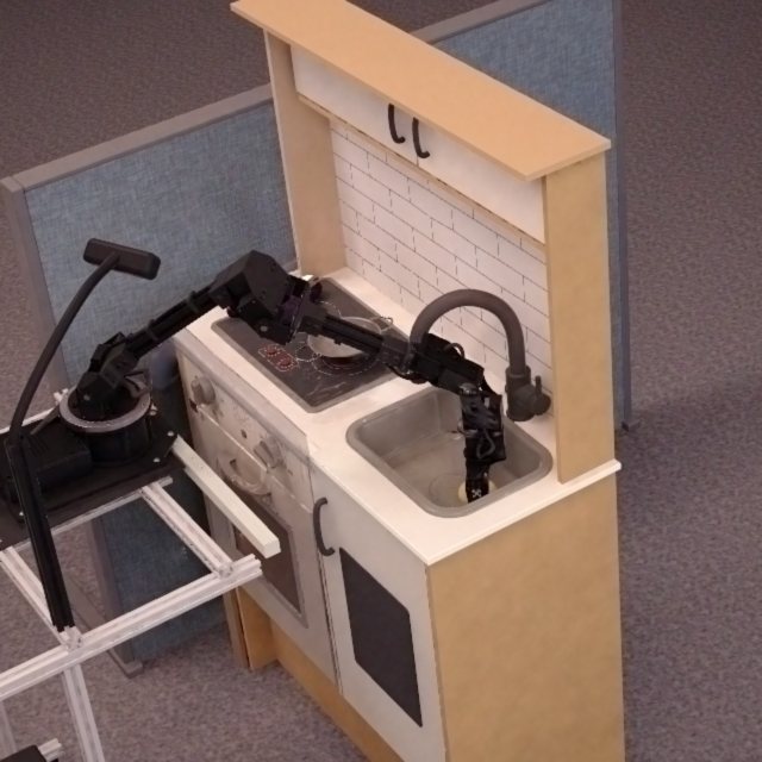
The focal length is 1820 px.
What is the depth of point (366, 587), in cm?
228.6
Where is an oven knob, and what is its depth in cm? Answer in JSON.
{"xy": [274, 457], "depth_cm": 235.9}
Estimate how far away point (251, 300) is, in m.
2.073
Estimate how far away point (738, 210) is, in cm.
392.5
